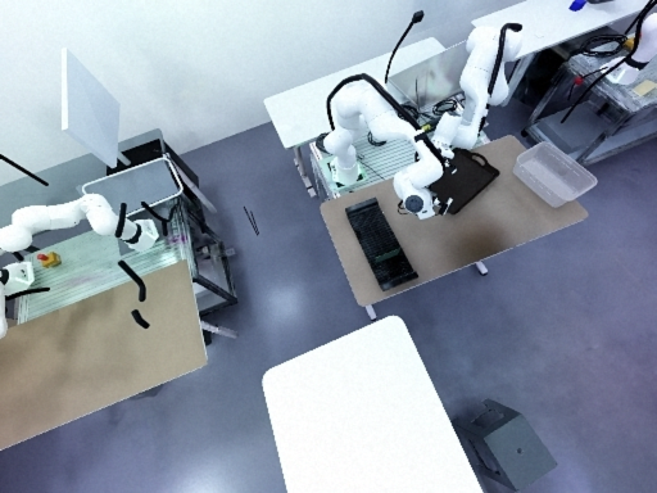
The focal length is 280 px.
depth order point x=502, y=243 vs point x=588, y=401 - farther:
point x=588, y=401
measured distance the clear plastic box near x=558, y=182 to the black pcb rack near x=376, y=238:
1.01 m
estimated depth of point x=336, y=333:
2.20 m
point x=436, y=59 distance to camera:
2.13 m
